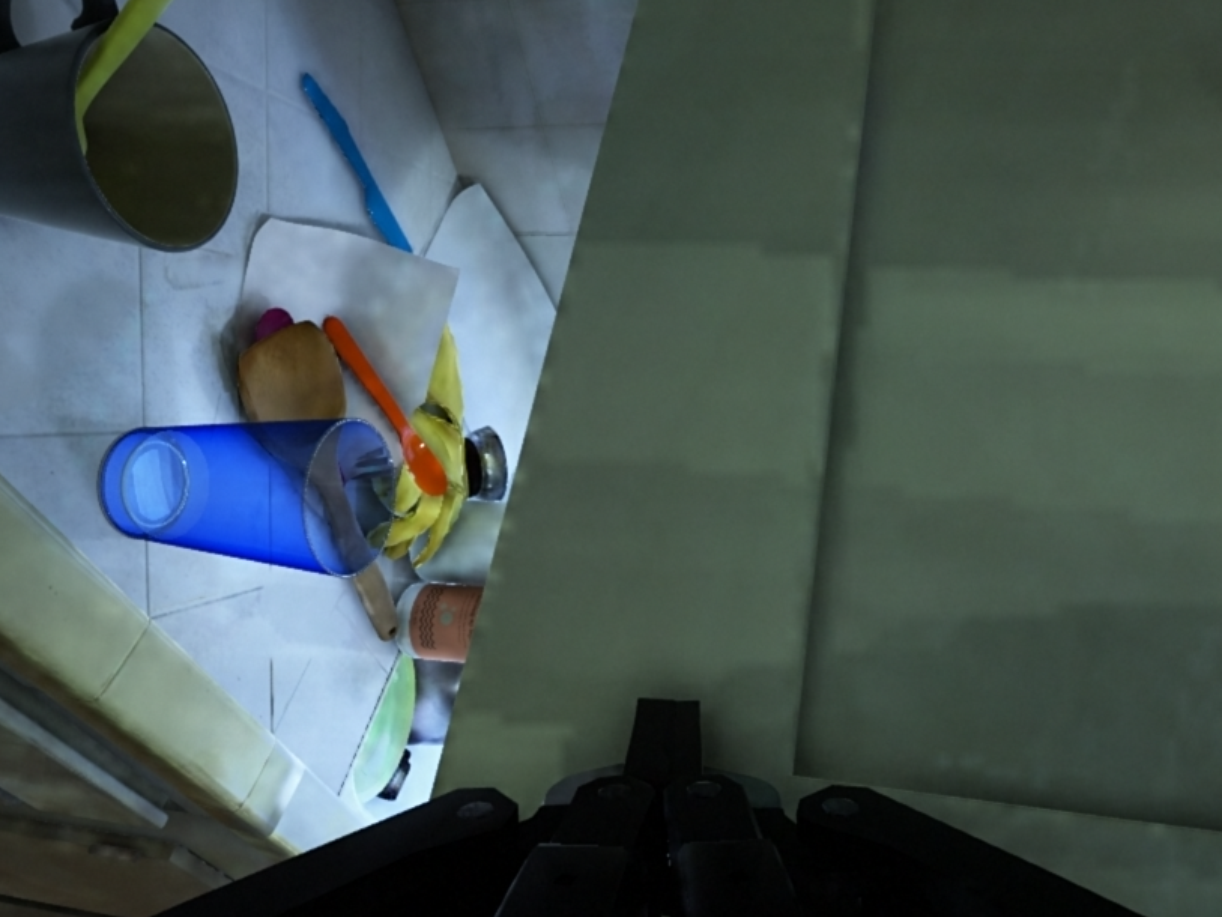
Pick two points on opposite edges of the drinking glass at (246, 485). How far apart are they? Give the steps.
Real size ≈ 7.3 cm
Endpoints: (246, 422), (246, 558)
Size in the image = 558 − 422 = 136 px
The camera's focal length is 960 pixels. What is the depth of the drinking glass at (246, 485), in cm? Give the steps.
Distance from the camera = focal length × real size ÷ size in the image = 960 × 7.3 ÷ 136 = 51.5 cm
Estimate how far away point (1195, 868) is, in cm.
16.2
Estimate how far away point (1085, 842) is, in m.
0.17
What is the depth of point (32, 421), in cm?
48.0
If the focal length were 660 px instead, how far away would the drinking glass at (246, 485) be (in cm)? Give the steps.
Distance from the camera = focal length × real size ÷ size in the image = 660 × 7.3 ÷ 136 = 35.4 cm
